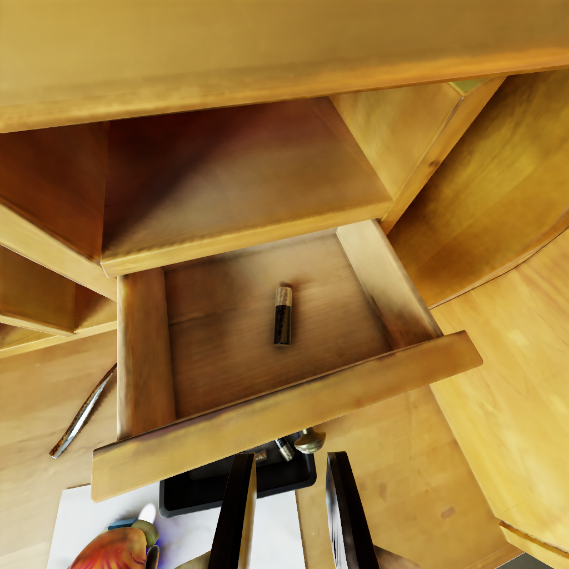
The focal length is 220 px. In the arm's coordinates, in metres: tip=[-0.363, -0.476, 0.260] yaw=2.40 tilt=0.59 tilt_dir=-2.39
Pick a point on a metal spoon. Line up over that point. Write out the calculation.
Metal spoon: at (56, 450)
Where the gripper would land: (277, 406)
Error right in the picture ~ -0.280 m
Error up in the picture ~ -0.050 m
Picture right, in the arm's axes = (cos(yaw), sin(yaw)) = (cos(2.40), sin(2.40)) = (-0.737, 0.675)
Picture up, in the arm's axes = (-sin(yaw), cos(yaw)) = (-0.675, -0.737)
Move = error right * picture right + error up * picture up = -0.280 * (-0.737, 0.675) + (-0.050) * (-0.675, -0.737) = (0.240, -0.152) m
Target = tip + move = (-0.363, -0.476) + (0.240, -0.152) = (-0.123, -0.628) m
Length of the move = sqrt(0.240**2 + (-0.152)**2) = 0.284 m
Lined up before the move (within 0.02 m)? 0.284 >= 0.02, so no
